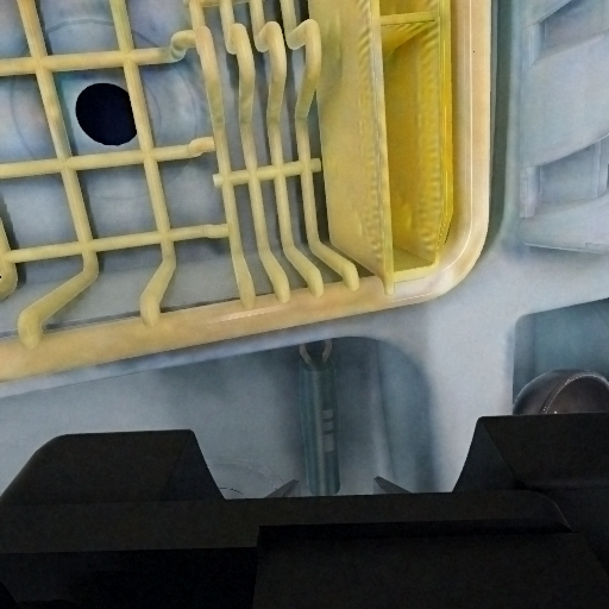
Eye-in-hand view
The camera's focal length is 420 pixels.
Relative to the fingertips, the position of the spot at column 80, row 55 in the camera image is higher.
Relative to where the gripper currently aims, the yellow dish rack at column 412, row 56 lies 1.3 cm to the right and 13.8 cm up.
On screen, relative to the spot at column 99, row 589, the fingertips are higher.
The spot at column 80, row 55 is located 16.4 cm from the end effector's fingertips.
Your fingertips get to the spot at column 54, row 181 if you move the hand 9.4 cm to the left, 10.4 cm up and 3.0 cm forward.
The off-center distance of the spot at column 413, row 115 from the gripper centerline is 1.5 cm to the right.
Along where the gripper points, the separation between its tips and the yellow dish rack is 0.8 cm.
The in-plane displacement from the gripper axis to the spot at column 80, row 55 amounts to 7.8 cm to the left and 14.0 cm up.
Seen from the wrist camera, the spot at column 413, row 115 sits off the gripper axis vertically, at 12.5 cm up.
